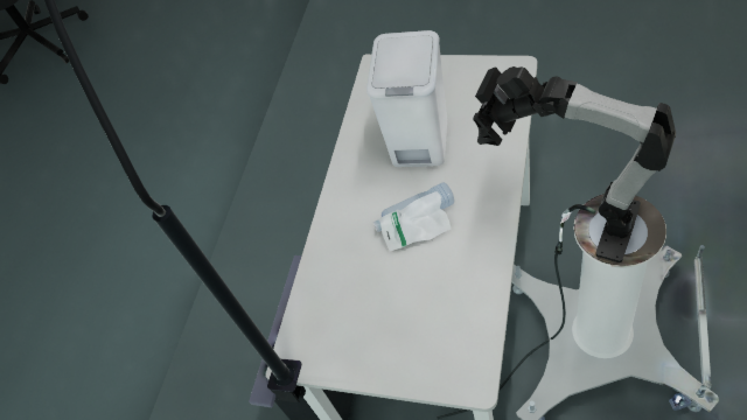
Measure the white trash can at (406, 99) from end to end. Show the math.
Physical size ~ 40.2 cm
Edges: (399, 32), (413, 166)
Size in pixels = sqrt((413 - 399)**2 + (166 - 32)**2) = 135 px
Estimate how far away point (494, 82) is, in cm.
168.2
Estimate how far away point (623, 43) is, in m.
3.329
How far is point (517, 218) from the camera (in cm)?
200.7
